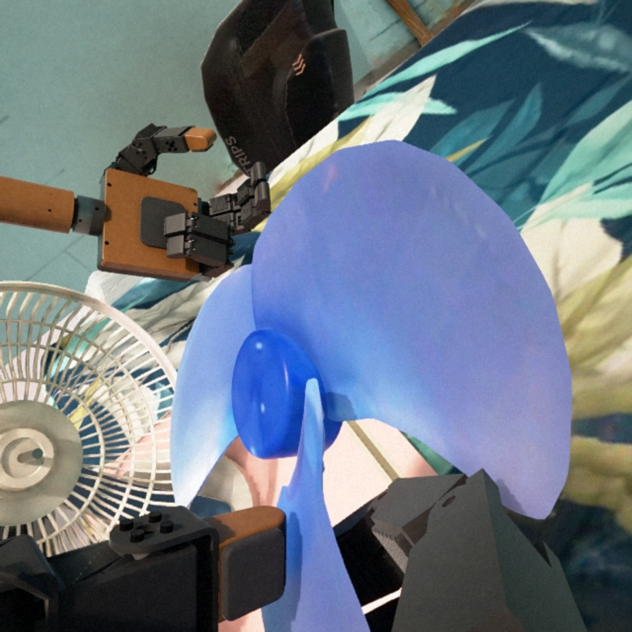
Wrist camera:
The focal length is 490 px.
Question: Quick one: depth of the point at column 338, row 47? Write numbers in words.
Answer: One thousand two hundred forty-nine millimetres.

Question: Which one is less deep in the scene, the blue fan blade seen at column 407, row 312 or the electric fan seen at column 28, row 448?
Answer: The blue fan blade.

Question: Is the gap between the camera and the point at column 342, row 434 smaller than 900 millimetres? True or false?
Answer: True.

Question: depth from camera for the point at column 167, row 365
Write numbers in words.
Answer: Four hundred eighty-six millimetres.

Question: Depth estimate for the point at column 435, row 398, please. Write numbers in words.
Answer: One hundred thirty-four millimetres.

